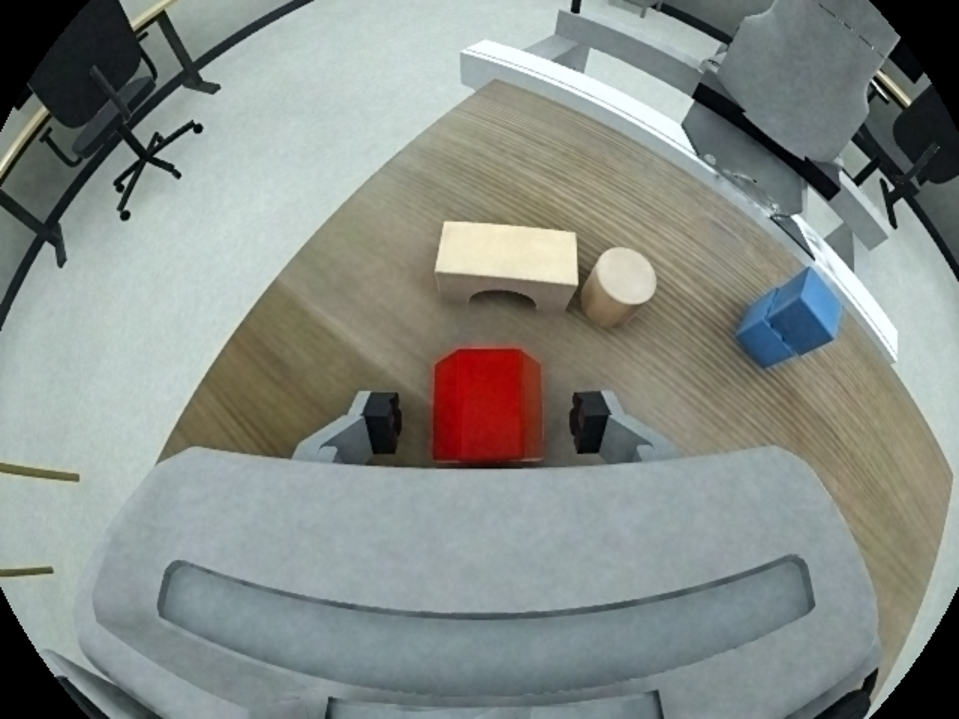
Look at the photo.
the red hexagonal block near column 469, row 429, width

Something like 4.1 centimetres.

Please tell me whether the blue block near column 772, row 345 or the red hexagonal block near column 469, row 429 is farther from the camera.

The blue block.

Estimate the camera's range to the wooden bridge block near column 495, row 250.

The wooden bridge block near column 495, row 250 sits about 15.3 centimetres away.

